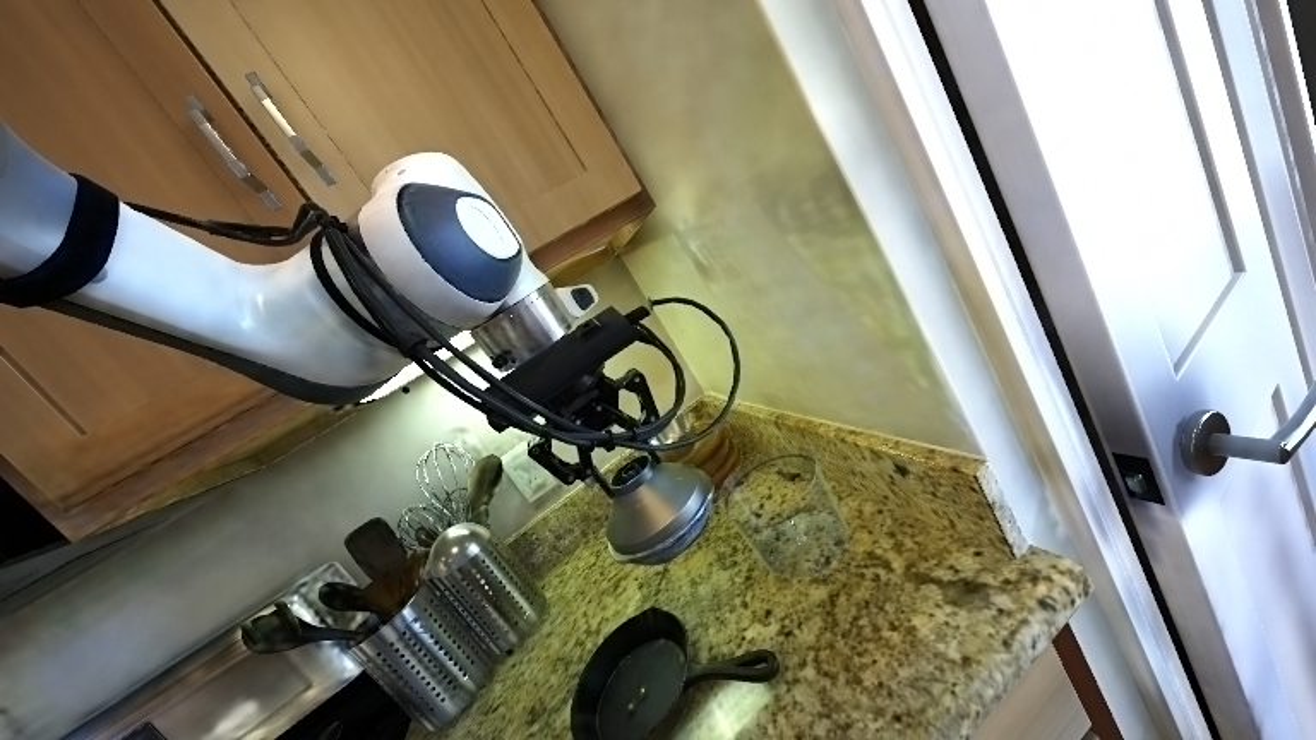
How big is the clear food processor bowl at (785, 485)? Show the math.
Actual size ≈ 16.0 cm
Opposite edges: (754, 455), (813, 573)
Size in the image = √((813 − 754)² + (573 − 455)²) = 132 px
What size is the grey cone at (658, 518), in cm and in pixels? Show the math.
Actual size ≈ 10.3 cm
Opposite edges: (654, 565), (664, 462)
Size in the image = √((664 − 654)² + (565 − 462)²) = 103 px
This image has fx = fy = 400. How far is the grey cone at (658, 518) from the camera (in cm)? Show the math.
Depth = focal length × actual size ÷ size in the image = 400 × 10.3 ÷ 103 = 40.0 cm
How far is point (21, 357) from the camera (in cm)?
39.6
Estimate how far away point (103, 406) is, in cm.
41.5
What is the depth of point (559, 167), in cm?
53.9
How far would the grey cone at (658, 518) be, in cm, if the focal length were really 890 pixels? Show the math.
Depth = focal length × actual size ÷ size in the image = 890 × 10.3 ÷ 103 = 89.0 cm
